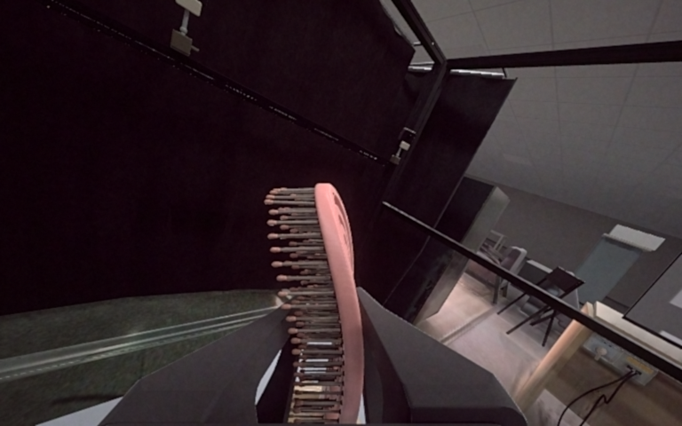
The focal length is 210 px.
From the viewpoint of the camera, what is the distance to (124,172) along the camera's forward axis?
73.1cm

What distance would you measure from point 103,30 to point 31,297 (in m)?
0.928

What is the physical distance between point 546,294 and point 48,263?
170.5 cm

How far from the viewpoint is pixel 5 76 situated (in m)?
0.527

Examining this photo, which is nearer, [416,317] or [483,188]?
[483,188]

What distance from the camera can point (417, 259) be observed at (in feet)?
4.813

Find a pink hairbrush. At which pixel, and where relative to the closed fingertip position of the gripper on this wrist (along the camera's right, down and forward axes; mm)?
[348,325], offset (8, -11, -46)

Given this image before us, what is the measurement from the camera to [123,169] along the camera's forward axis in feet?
2.378

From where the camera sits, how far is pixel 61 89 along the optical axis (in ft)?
1.880

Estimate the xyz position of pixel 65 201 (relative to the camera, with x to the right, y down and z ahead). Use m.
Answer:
(-0.882, -0.038, 0.676)

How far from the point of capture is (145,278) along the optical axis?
3.011 ft

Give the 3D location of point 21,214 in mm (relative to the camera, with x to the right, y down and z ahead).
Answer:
(-975, 4, 646)

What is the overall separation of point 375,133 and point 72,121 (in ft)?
3.738

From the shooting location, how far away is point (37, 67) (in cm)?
53.9

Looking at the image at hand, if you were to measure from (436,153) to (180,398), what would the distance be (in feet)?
4.552

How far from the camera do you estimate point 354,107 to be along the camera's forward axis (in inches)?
41.65

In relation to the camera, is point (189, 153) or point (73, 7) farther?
point (189, 153)

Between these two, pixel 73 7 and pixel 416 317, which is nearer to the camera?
pixel 73 7
